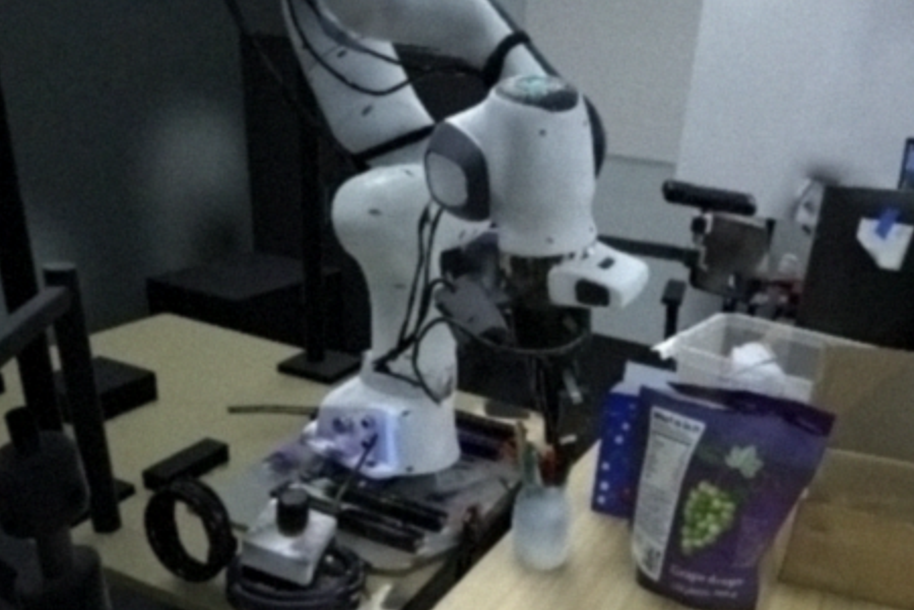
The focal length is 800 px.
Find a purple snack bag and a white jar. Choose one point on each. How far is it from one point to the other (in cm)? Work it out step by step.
Purple snack bag: at (695, 560), depth ≈ 81.7 cm
White jar: at (539, 541), depth ≈ 85.4 cm
Difference in the image plane ≈ 16.0 cm
Depth difference = 85.4 - 81.7 = 3.7 cm
Total distance = √(difference in the image plane² + depth difference²) = √(16.0² + 3.7²) = 16.4 cm
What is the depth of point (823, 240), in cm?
135.3
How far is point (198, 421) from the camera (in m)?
1.25
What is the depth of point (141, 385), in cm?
126.2
